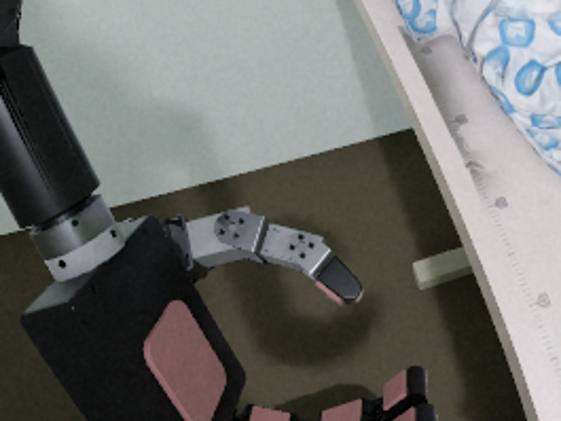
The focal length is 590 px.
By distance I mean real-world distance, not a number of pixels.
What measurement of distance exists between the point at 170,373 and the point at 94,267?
70 mm

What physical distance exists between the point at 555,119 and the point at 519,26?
0.319 feet

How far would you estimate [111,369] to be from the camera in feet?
0.883

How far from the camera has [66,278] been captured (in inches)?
11.49

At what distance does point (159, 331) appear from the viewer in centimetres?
31.1

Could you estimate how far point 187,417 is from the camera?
1.007ft

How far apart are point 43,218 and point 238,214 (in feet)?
0.423

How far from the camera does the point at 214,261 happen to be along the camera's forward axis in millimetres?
388

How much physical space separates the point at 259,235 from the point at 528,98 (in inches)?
13.64

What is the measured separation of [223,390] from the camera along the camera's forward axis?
1.147ft

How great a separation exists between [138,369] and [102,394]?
0.023 metres

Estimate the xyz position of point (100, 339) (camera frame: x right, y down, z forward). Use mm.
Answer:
(-85, 63, 269)

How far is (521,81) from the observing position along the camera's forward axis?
0.562 metres

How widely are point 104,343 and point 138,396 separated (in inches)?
1.30

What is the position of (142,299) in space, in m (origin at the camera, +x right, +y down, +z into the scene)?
(-0.074, 0.049, 0.313)

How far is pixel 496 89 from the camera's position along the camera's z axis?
55.5cm

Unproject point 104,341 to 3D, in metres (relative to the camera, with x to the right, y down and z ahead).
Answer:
(-0.084, 0.064, 0.272)

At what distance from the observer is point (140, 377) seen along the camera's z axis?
0.942ft
